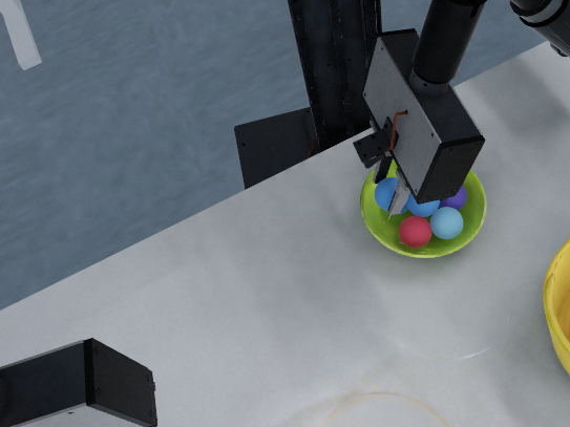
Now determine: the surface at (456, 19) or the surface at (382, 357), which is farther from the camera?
The surface at (382, 357)

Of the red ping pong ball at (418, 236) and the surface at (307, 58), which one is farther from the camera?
The surface at (307, 58)

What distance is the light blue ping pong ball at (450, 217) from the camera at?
Roughly 71.4 cm

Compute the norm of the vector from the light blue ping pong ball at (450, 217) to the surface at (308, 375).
Roughly 25.0 cm

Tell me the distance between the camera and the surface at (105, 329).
Roughly 77.7 cm

